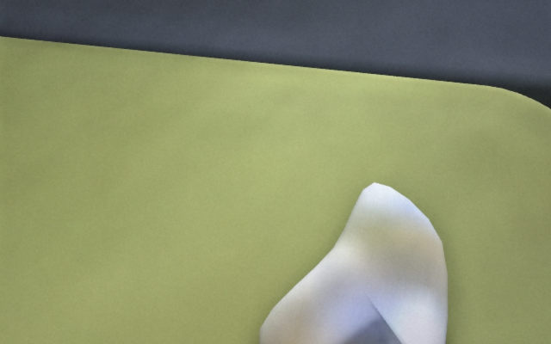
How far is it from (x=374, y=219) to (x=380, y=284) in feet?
0.082

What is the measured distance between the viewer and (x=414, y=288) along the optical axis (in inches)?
8.57

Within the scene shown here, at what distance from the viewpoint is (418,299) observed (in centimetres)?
21.5

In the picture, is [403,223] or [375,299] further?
[403,223]

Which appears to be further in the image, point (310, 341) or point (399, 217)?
point (399, 217)

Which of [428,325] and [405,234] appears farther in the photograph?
[405,234]

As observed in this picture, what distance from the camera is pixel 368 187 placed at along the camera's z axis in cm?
25.2

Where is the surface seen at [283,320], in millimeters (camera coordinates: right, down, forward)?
(2, 42, 216)

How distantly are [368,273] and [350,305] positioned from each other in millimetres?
12

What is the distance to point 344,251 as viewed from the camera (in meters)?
0.230

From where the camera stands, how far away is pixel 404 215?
0.784 feet

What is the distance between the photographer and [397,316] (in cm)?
21.1

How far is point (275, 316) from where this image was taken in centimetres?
21.8

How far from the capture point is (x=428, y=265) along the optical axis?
224 mm

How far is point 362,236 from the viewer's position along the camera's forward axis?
0.233m

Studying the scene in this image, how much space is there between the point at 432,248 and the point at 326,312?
4.0 centimetres

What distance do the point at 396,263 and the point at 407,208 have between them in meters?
0.025

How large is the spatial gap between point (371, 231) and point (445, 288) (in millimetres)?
28

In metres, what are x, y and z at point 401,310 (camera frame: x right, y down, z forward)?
(0.035, 0.039, 0.213)

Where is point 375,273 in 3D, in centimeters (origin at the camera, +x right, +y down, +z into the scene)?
(2.9, 2.9, 22.3)
